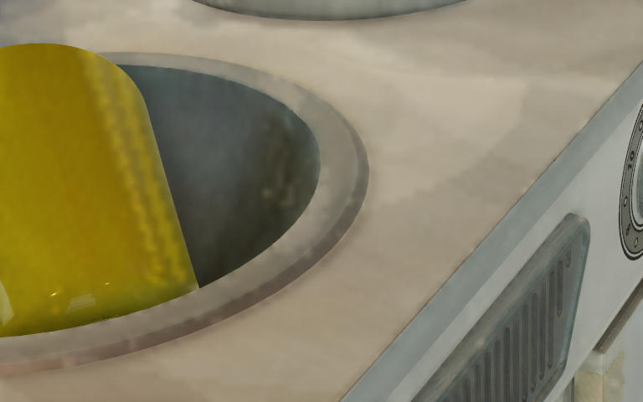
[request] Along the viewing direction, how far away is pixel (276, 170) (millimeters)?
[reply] ~429 mm
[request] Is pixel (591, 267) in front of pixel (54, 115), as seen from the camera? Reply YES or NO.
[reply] NO
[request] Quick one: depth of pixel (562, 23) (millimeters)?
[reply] ~463 mm
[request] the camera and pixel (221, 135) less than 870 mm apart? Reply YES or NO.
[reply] YES
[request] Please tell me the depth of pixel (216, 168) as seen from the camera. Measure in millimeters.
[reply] ~447 mm
